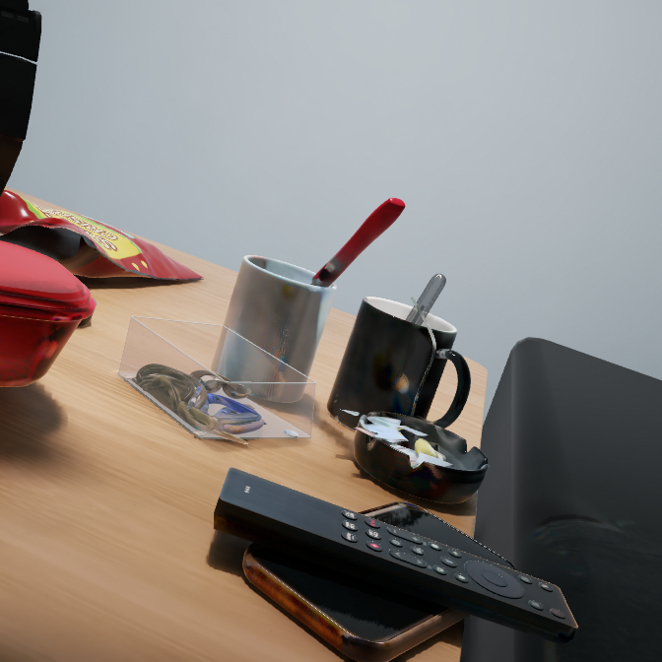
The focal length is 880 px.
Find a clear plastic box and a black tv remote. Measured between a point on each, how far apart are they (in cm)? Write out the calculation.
Clear plastic box: at (165, 364), depth ≈ 59.1 cm
Black tv remote: at (276, 513), depth ≈ 42.0 cm
Offset in the image plane ≈ 9.4 cm
Depth offset = 59.1 − 42.0 = 17.1 cm
Distance = √(offset in the image plane² + depth offset²) = √(9.4² + 17.1²) = 19.5 cm
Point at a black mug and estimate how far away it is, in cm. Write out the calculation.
Pixel: (400, 363)
Edge pixels: (340, 363), (466, 363)
Apparent size = 466 − 340 = 126 px
Real size ≈ 9.9 cm
Depth = focal length × real size ÷ apparent size = 880 × 9.9 ÷ 126 = 69.1 cm
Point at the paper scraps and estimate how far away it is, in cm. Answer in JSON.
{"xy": [386, 425], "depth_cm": 62.6}
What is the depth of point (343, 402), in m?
0.678
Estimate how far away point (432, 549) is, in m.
0.443
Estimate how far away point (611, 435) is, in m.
1.107
